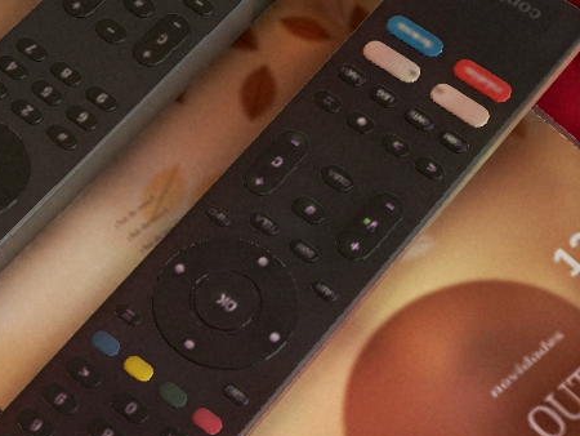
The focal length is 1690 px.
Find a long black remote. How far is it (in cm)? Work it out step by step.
Location: (286, 283)
Edges: (194, 202), (336, 334)
Span in the image = √((336 - 194)² + (334 - 202)²) = 194 px
Real span ≈ 4.9 cm
Depth = focal length × real span / span in the image = 1690 × 4.9 / 194 = 42.7 cm
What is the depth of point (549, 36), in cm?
44.4
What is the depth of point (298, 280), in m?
0.414
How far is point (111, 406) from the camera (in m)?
0.400
